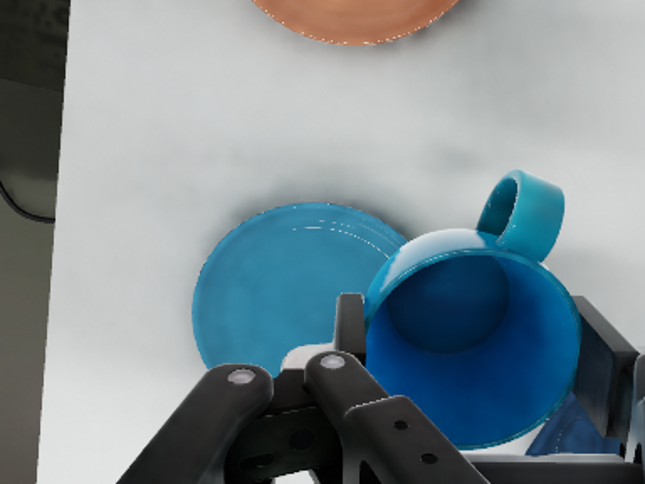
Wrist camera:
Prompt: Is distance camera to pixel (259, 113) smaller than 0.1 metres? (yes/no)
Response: no

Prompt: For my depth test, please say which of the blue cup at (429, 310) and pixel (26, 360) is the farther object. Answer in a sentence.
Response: Comparing how far the blue cup at (429, 310) and pixel (26, 360) are from the camera, the farther is pixel (26, 360).

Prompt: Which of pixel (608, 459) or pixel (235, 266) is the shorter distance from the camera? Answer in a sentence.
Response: Of pixel (608, 459) and pixel (235, 266), the camera is closer to pixel (608, 459).

